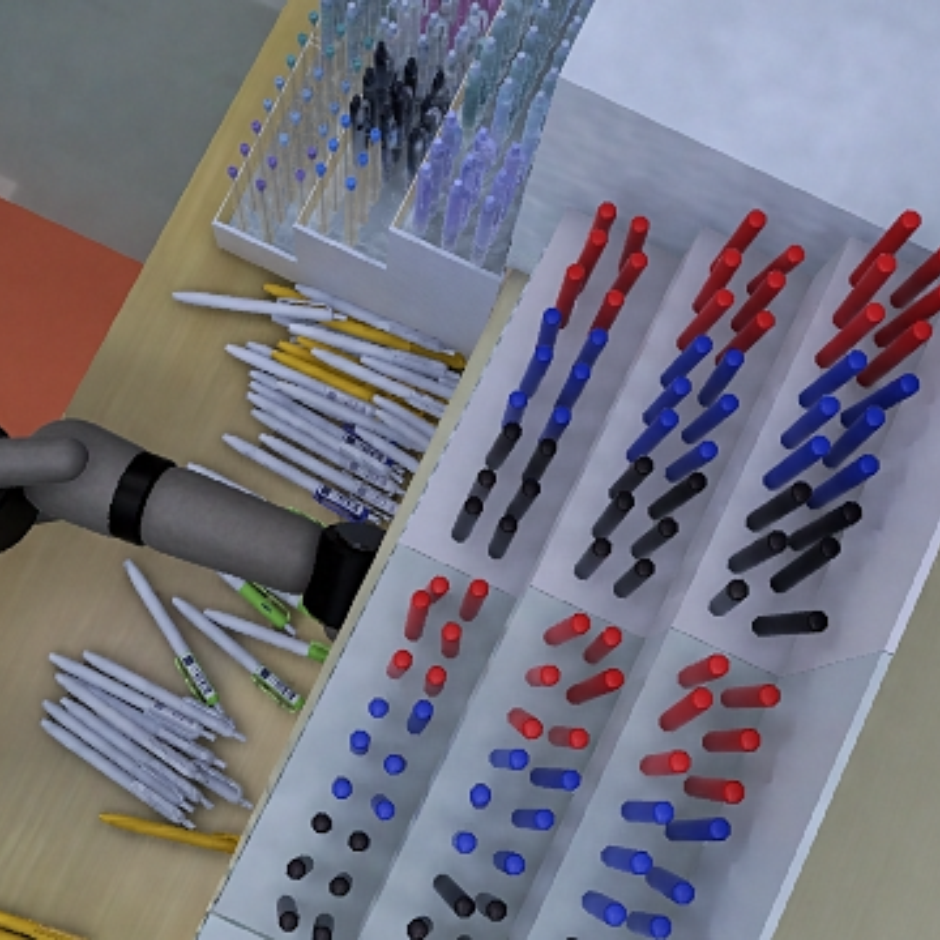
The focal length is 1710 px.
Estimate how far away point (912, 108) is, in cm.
83.5
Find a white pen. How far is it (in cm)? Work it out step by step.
Position in the image: (150, 800)
Edges: (41, 720), (192, 827)
Size in pixels = sqrt((192 - 41)**2 + (827 - 720)**2) = 185 px
Real size ~ 14.4 cm
Distance = focal length * real size / size in pixels = 1710 * 14.4 / 185 = 133.1 cm
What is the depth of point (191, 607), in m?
1.360
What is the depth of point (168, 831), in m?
1.325
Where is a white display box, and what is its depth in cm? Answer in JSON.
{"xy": [766, 429], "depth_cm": 81.9}
